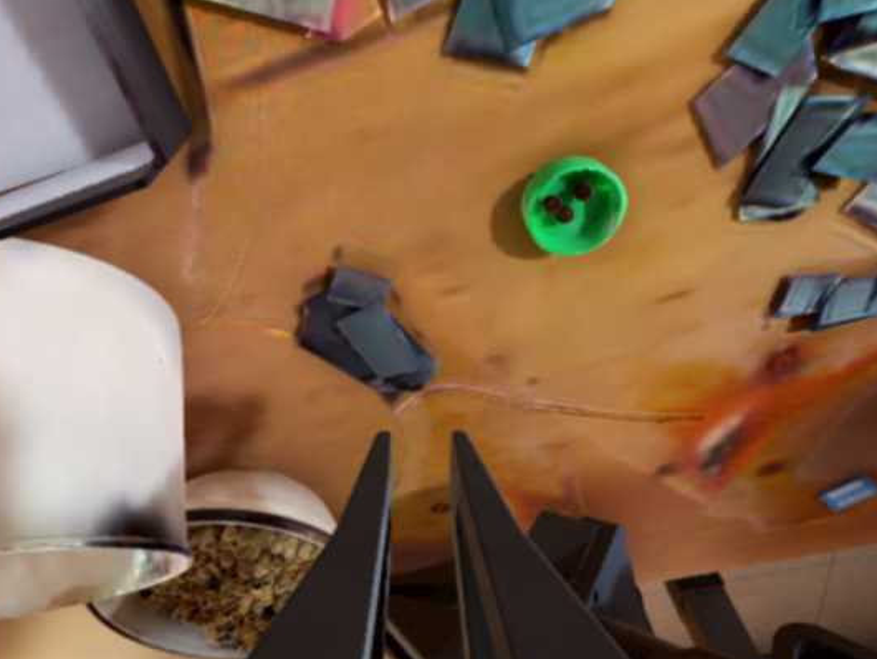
**Question:** From the tips of the fingers, how far is it to the dark scraps @ [379, 351] (cm)? Roughly is fine. Use a full sentence.
**Answer:** Measured from the fingertips, the dark scraps @ [379, 351] are 7 cm away.

**Question:** How far into the scene is the white bowl @ [282, 499], counting from the camera (cm)? Roughly is fine. Use a full sentence.
**Answer:** The photo places the white bowl @ [282, 499] at a depth of 20 cm.

**Question:** Give the straight-line distance between the spot at [599, 366] and the tool tip. [cm] Roughly is fine. Use a full sentence.
**Answer:** The gap between the jaw tips and the spot at [599, 366] is about 11 cm.

**Question:** how much further does the gripper need to advance to be level with the spot at [675, 302]
[cm] Roughly is fine. Use a full sentence.
**Answer:** The forward offset of the spot at [675, 302] from the gripper's fingertips along the gripper's pointing direction is 7 cm.

**Question:** In this image, how far are the gripper's fingertips from the spot at [601, 507] (cm)? Roughly is fine. Use a full sentence.
**Answer:** The gap from the gripper tips to the spot at [601, 507] is around 18 cm.

**Question:** You're trying to reach the white bowl @ [282, 499]. Move left or right? Use a full sentence.
**Answer:** Horizontally, the white bowl @ [282, 499] is offset from the gripper to the left.

